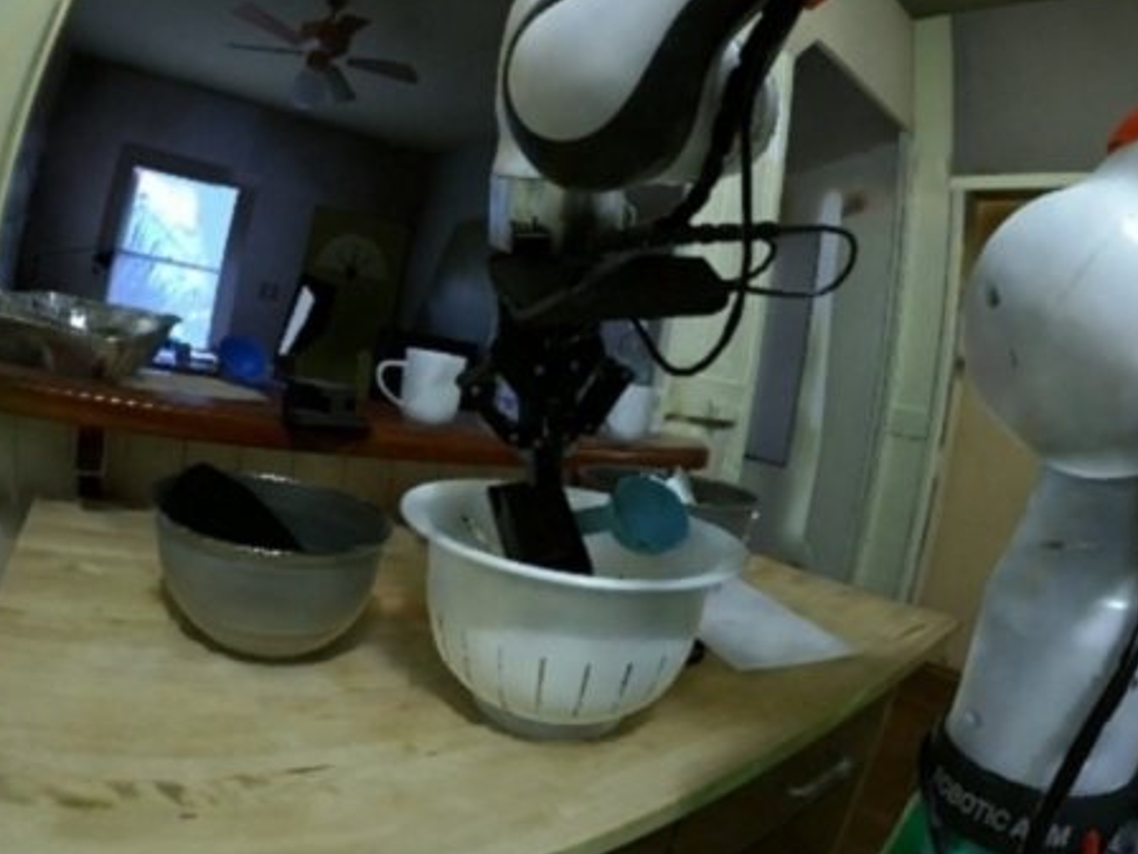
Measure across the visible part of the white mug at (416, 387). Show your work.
Physical span ≈ 9.9 cm
Opposite edges: (410, 423), (424, 350)
Apparent span = √((424 - 410)² + (423 - 350)²) = 74 px
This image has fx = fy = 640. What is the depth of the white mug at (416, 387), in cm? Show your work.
Distance from the camera = focal length × physical span / apparent span = 640 × 9.9 / 74 = 85.6 cm
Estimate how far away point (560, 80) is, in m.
0.242
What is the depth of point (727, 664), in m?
0.576
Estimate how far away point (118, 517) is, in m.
0.566
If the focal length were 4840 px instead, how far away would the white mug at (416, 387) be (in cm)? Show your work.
Distance from the camera = focal length × physical span / apparent span = 4840 × 9.9 / 74 = 647.5 cm
